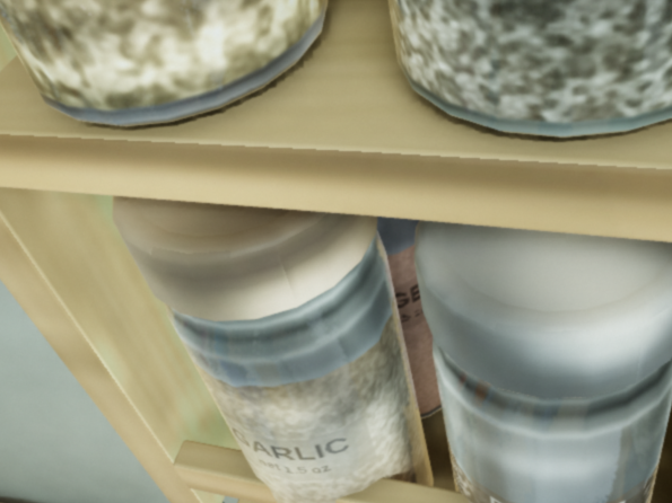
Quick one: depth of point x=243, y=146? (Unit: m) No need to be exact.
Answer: About 0.09 metres.
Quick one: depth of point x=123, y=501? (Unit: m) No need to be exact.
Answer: About 0.44 metres.
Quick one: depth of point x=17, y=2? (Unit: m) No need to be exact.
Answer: About 0.08 metres.
